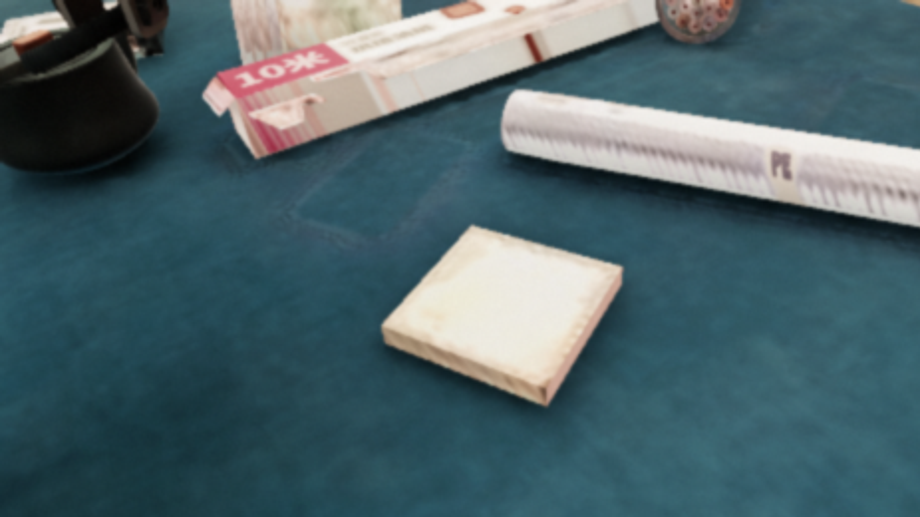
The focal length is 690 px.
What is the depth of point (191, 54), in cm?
54.3
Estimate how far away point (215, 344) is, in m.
0.305
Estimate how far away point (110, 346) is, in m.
0.308
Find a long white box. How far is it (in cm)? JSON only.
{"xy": [308, 90], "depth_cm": 41.3}
